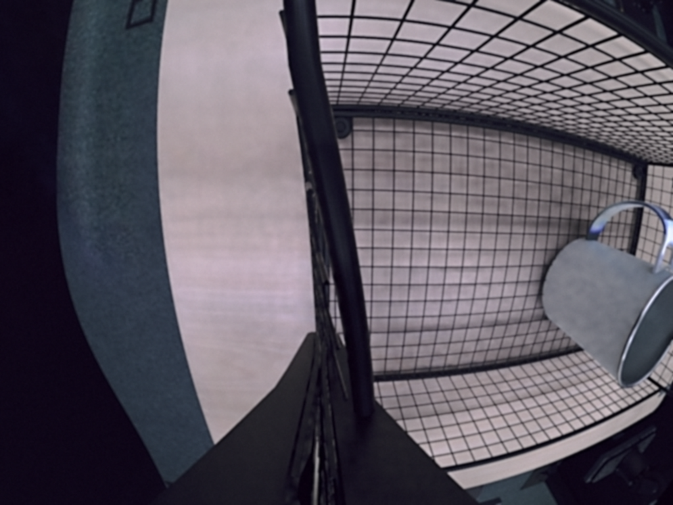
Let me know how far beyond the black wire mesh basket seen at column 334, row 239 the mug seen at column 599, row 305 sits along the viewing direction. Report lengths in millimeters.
106 mm.
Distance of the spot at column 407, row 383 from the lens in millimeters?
246 mm.
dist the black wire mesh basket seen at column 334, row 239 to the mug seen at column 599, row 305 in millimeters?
206 mm.
